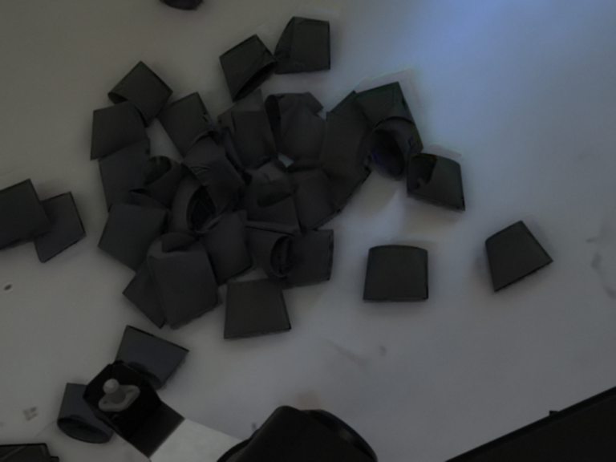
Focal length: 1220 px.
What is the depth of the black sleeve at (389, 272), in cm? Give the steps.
True span: about 4.1 cm
Edge pixels: (365, 272), (428, 272)
Span in the image = 428 - 365 = 63 px
Distance = focal length * true span / span in the image = 1220 * 4.1 / 63 = 79.4 cm
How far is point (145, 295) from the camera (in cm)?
80.3
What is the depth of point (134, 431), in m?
0.58
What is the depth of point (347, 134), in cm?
85.2
